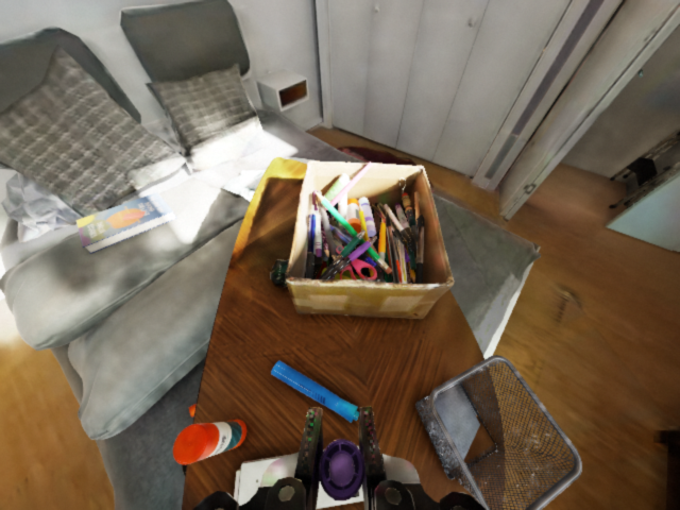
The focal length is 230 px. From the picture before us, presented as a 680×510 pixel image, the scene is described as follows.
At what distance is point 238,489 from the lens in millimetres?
241

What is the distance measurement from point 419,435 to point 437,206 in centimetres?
101.3

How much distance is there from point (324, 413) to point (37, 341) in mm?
771

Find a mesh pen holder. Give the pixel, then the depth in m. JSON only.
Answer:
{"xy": [445, 403], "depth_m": 0.295}

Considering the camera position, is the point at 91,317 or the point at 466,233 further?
the point at 466,233

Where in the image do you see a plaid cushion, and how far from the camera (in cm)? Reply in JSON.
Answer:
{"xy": [107, 142], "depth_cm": 100.4}

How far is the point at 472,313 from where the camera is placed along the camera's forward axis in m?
0.858

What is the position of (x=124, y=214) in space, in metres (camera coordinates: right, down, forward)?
(-0.697, -0.133, 0.754)

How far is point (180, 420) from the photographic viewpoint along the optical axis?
649 millimetres

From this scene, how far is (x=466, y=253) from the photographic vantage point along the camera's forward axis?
39.13 inches

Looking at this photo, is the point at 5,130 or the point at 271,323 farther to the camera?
the point at 5,130

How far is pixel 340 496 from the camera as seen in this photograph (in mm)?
84

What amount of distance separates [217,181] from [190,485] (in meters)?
1.305

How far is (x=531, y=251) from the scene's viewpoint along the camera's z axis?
1028 mm

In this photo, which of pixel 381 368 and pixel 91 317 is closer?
pixel 381 368

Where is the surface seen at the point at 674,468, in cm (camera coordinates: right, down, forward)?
(130.3, 83.1, 90.7)

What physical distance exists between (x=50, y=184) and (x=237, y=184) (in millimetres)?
715

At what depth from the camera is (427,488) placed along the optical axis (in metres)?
0.254

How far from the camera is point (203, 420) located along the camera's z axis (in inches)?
11.16
